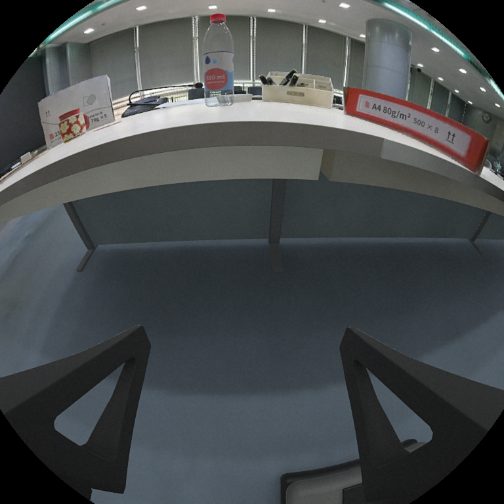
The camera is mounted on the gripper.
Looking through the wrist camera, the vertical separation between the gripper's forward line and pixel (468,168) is 130 millimeters up.
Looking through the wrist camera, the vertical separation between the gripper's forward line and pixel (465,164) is 135 millimeters up.
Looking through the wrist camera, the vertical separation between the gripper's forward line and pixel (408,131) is 182 millimeters up.
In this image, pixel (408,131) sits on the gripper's right.
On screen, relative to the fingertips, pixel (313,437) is lower.
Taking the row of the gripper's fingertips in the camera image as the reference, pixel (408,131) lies above it.
